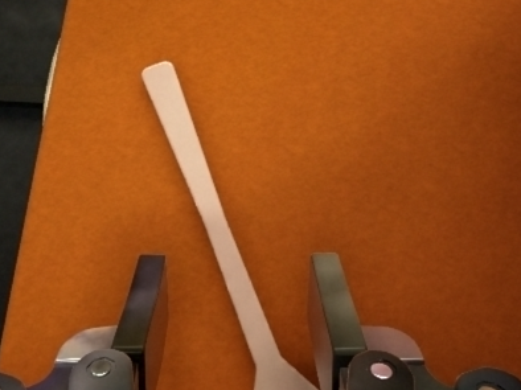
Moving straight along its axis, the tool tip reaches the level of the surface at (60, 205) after 0.03 metres.
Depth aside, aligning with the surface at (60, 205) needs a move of 0.06 metres left and 0.01 metres up.
